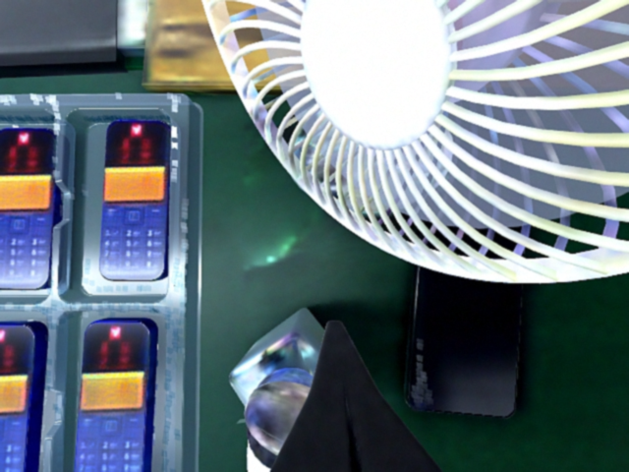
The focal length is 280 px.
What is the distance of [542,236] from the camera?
23.7 centimetres

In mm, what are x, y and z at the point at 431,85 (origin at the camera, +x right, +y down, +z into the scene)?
(26, -34, 62)

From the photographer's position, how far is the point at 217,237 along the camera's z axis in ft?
0.776

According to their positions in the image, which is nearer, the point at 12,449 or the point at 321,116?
the point at 321,116

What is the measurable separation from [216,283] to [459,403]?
0.710 ft

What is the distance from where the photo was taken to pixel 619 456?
0.228 meters

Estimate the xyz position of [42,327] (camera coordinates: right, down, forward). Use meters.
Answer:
(-0.218, 0.074, 0.225)

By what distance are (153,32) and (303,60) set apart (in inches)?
8.66

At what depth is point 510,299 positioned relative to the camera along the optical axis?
22.4cm

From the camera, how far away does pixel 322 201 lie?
5.48 inches

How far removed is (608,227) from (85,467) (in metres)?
0.332

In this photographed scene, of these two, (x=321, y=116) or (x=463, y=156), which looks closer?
(x=463, y=156)

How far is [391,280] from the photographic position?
235 mm

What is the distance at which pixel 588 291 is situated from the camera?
0.235 m

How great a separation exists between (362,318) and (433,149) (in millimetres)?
184

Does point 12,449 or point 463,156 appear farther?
point 12,449

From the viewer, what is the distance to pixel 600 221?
0.780ft
